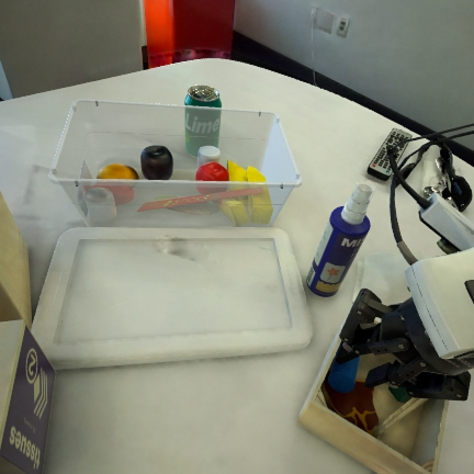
At full length, the bin lid at pixel <255, 304> measures close to 0.335 m.
Between the dark toy at pixel <154, 157> and the bin lid at pixel <255, 304>, the one closer to the camera is the bin lid.
